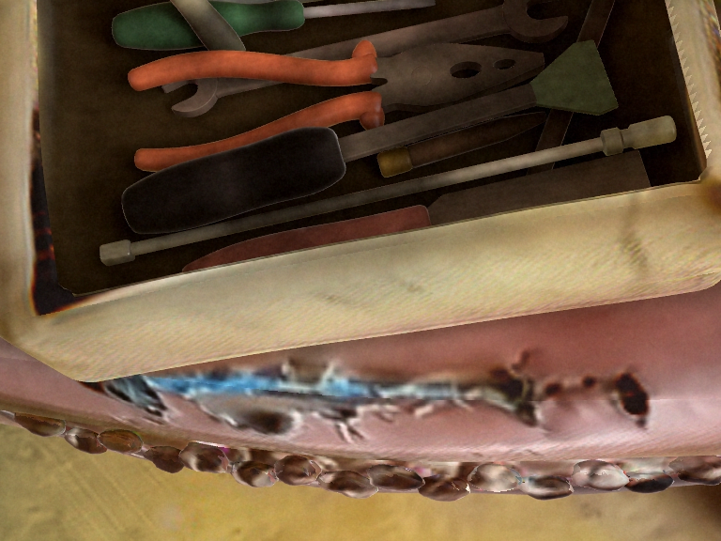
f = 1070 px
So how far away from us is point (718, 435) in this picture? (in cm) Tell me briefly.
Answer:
The camera is 43.4 cm from point (718, 435).
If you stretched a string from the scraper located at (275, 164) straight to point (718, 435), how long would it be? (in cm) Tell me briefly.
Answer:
Straight line: 21.0 cm.
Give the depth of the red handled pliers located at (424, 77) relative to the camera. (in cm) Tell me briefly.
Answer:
43.4 cm.
